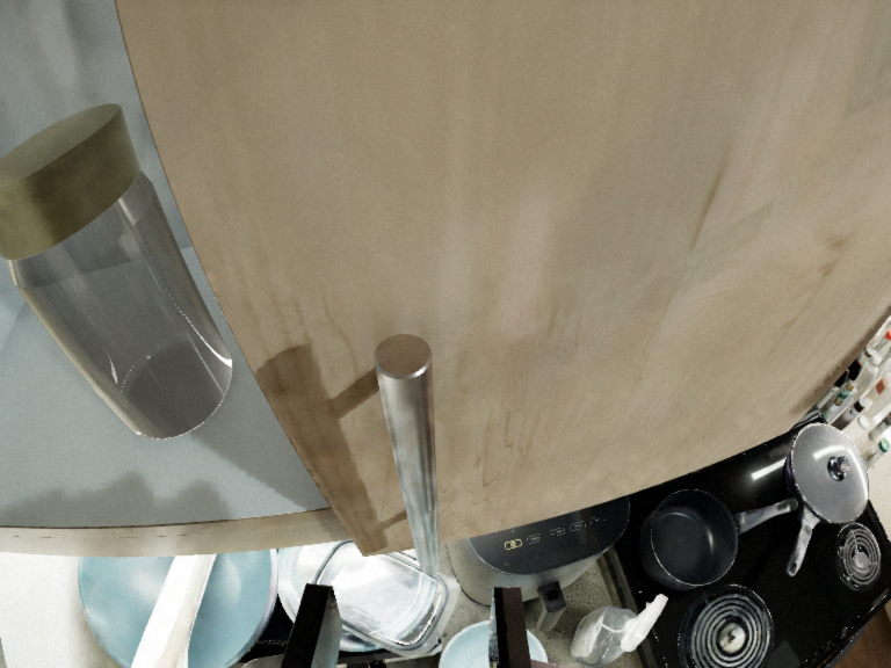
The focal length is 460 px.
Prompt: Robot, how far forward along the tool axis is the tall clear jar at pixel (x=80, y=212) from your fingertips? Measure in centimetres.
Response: 8.2 cm.

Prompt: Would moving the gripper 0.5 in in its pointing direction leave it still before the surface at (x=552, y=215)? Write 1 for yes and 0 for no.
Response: 1

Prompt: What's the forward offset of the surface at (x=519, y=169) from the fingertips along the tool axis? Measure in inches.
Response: 0.7 in.

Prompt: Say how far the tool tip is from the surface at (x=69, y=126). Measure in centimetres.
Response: 27.4 cm.

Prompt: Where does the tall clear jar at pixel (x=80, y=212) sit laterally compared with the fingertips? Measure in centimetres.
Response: 16.0 cm left.

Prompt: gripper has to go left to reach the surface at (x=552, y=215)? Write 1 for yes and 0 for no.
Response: 0

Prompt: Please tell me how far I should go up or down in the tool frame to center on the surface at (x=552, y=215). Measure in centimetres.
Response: 10.3 cm up.

